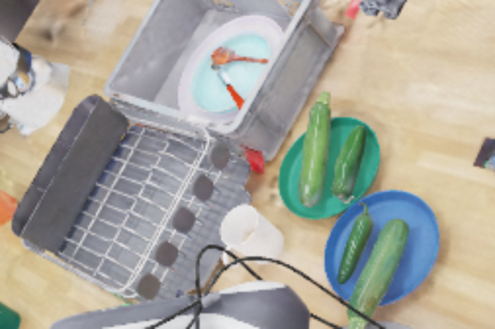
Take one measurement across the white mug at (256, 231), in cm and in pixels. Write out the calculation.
Actual span ≈ 9.7 cm
Endpoints: (221, 228), (281, 234)
Span in the image = √((281 - 221)² + (234 - 228)²) = 60 px
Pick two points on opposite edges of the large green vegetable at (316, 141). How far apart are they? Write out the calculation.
Actual span ≈ 19.7 cm
Endpoints: (308, 207), (323, 92)
Span in the image = √((323 - 308)² + (207 - 92)²) = 116 px
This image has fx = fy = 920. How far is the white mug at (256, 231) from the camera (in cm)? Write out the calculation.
Distance = focal length · actual span / span in the image = 920 · 9.7 / 60 = 148.7 cm
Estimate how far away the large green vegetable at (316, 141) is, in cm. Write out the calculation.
Distance = focal length · actual span / span in the image = 920 · 19.7 / 116 = 156.2 cm
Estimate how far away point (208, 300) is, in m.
0.879
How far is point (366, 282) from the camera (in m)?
1.279
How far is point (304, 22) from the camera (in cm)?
154.6
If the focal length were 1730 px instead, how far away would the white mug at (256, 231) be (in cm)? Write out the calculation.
Distance = focal length · actual span / span in the image = 1730 · 9.7 / 60 = 279.7 cm
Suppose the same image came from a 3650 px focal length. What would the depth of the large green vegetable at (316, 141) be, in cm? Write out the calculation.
Distance = focal length · actual span / span in the image = 3650 · 19.7 / 116 = 619.9 cm
